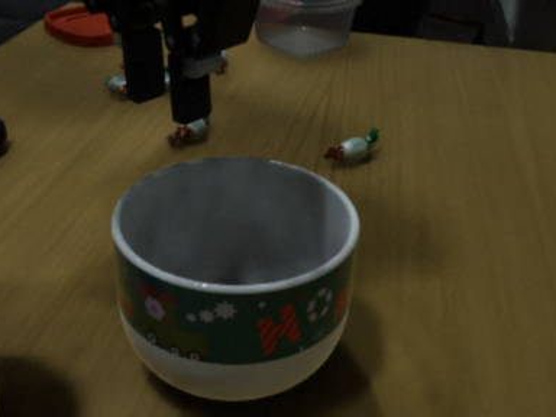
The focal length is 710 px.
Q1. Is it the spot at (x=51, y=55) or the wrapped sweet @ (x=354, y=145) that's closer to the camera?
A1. Should be the wrapped sweet @ (x=354, y=145).

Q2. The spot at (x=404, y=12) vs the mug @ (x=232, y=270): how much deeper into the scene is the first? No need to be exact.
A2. About 61 centimetres.

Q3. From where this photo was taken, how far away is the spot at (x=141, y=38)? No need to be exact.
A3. Depth: 37 centimetres.

